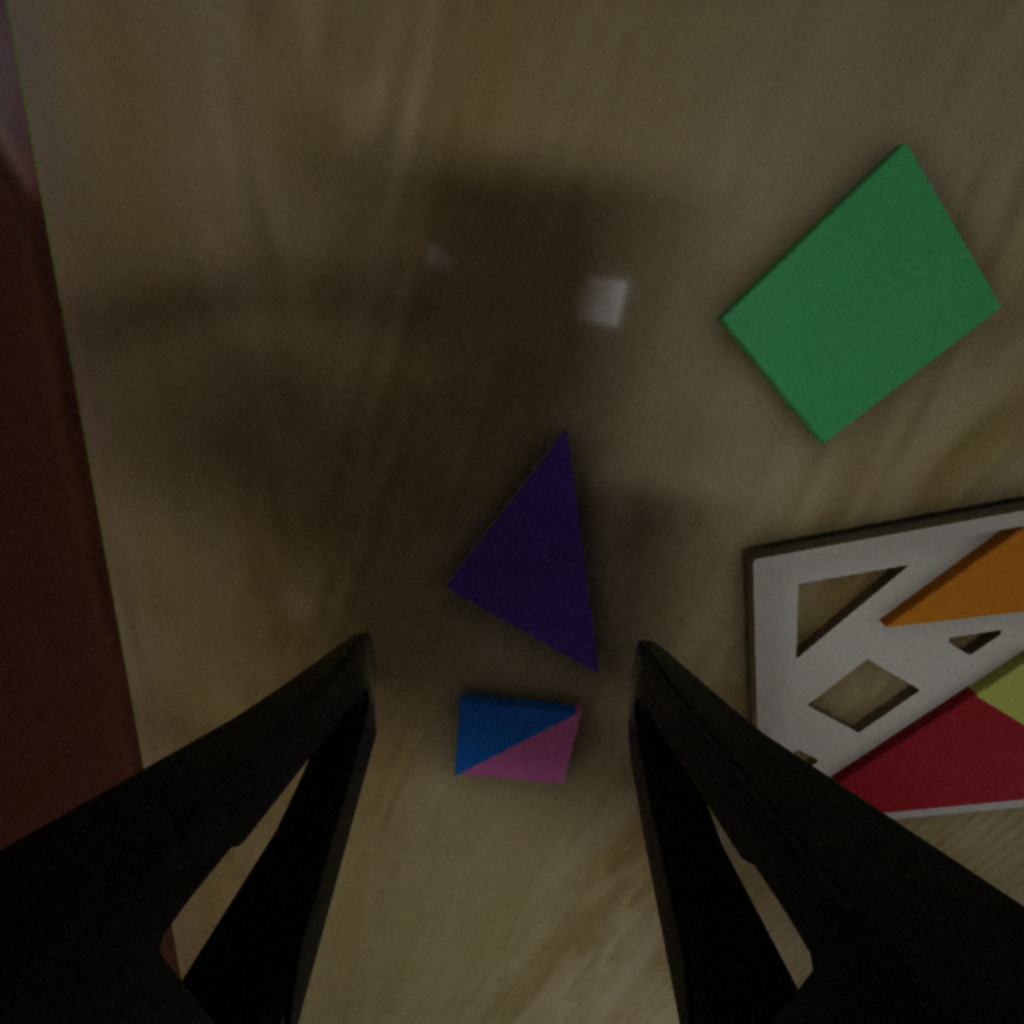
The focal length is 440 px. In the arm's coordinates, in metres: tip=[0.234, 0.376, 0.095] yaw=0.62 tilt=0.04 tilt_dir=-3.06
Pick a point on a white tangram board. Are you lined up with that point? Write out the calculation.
White tangram board: at (782, 692)
Spot straight below the gripper: (508, 583)
Offset right in the picture: about 0.089 m
Offset up in the picture: about -0.039 m
Picture right, in the arm's axes = (cos(yaw), sin(yaw)) = (cos(0.62), sin(0.62)) = (0.814, 0.581)
Picture up, in the arm's axes = (-sin(yaw), cos(yaw)) = (-0.581, 0.814)
Move = offset right * picture right + offset up * picture up = 0.089 * (0.814, 0.581) + (-0.039) * (-0.581, 0.814) = (0.095, 0.020) m
Target = tip + move = (0.234, 0.376) + (0.095, 0.020) = (0.329, 0.396) m
Distance to move = sqrt(0.095^2 + 0.020^2) = 0.097 m
Lined up (within 0.02 m)? 0.097 >= 0.02, so no
